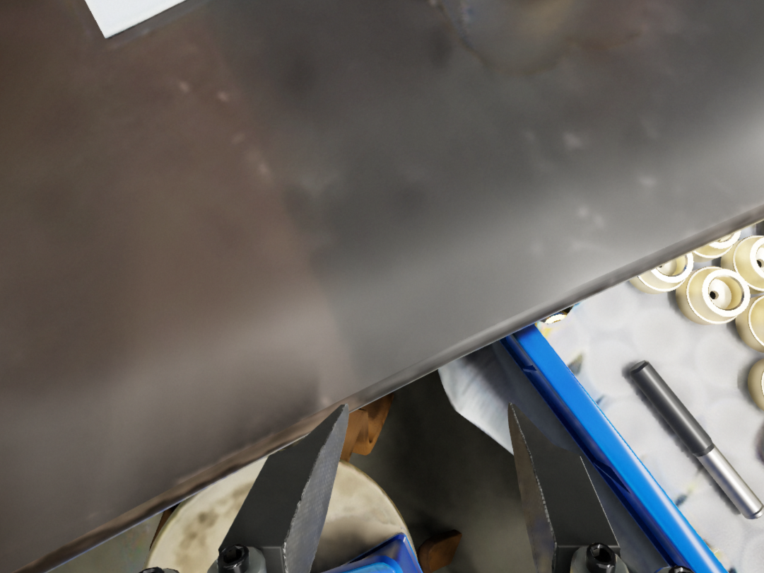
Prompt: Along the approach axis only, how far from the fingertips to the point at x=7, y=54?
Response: Around 11.6 centimetres to go.

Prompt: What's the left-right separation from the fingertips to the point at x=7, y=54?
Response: 21.2 centimetres to the left to line up with the point at x=7, y=54.

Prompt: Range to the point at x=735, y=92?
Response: I'd estimate 22.0 centimetres.

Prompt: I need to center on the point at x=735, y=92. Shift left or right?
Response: Looks like right.

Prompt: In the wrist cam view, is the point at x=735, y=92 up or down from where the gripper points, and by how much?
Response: Shift 10.6 centimetres up to line up.

